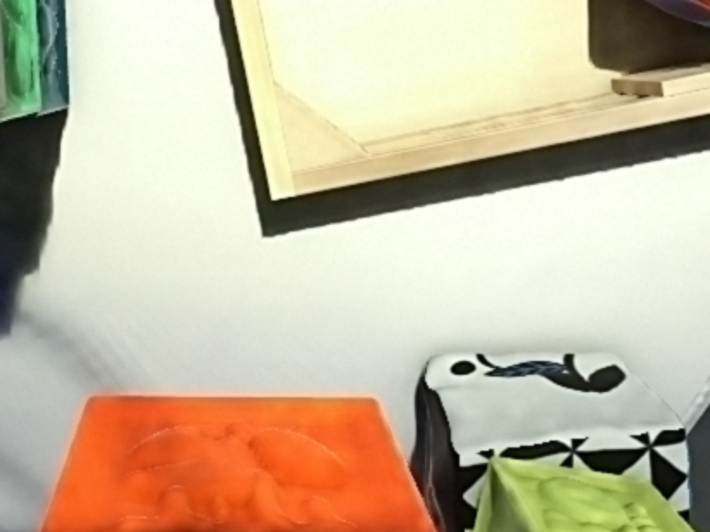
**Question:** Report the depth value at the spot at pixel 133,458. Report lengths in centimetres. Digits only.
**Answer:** 15.0

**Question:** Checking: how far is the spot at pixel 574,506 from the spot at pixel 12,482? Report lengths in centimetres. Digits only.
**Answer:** 23.9

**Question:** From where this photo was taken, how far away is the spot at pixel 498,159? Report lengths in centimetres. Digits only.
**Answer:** 39.0

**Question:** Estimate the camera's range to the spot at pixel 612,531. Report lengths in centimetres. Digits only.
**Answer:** 29.6

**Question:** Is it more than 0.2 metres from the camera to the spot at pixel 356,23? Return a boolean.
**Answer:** True

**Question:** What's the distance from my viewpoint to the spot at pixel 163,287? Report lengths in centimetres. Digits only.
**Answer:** 38.9

